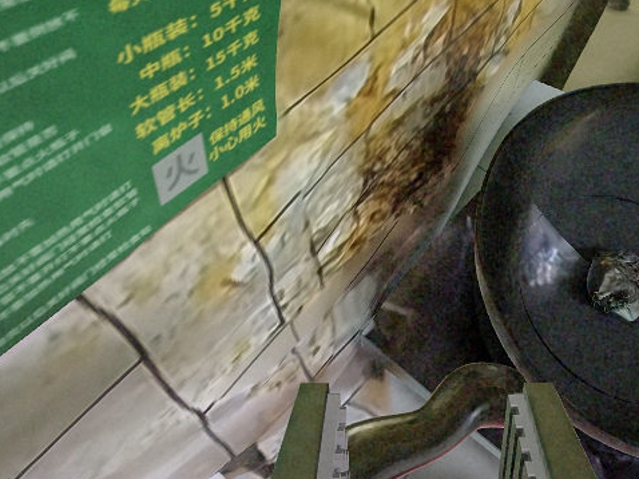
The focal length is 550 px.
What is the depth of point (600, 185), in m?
0.51
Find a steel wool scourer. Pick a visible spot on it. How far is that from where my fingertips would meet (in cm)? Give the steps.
Where the fingertips would meet: pixel (425, 447), depth ≈ 9.4 cm
Steel wool scourer: pixel (614, 277), depth ≈ 41.4 cm
Forward = object depth − fingertip depth = 41.4 − 9.4 = 32.0 cm
Right of the fingertips ≈ 16.0 cm
Down from the fingertips ≈ 3.1 cm
Total distance = √(forward² + right² + down²) = √(32.0² + 16.0² + 3.1²) = 35.9 cm
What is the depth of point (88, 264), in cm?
19.6
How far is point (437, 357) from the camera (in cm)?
45.7
